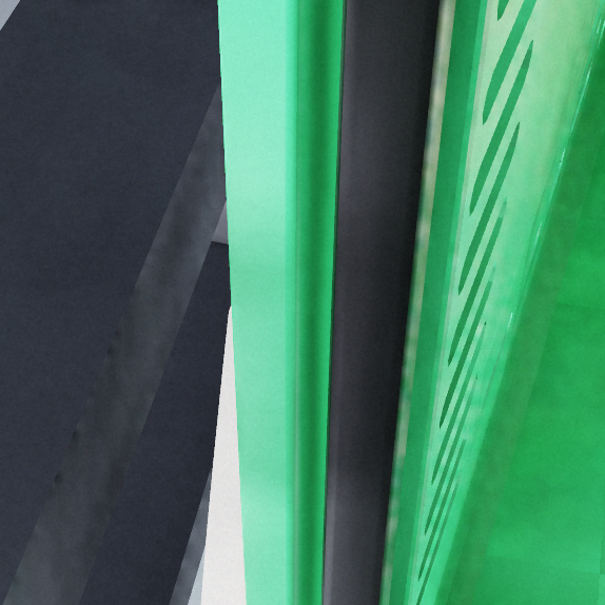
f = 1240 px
State the lateral offset of the spot at (214,483) with respect to the gripper tips. Use centimetres.

left by 2.4

Determine the left-right offset of the spot at (524,160) from the fingertips. Use centimetres.

right by 3.1

By how much should the gripper move forward to bring its tips level with the spot at (214,483)? Use centimetres. Digits only.

15.3

What is the distance between the camera and the spot at (524,160)? Use centimetres. Digits only.

18.2

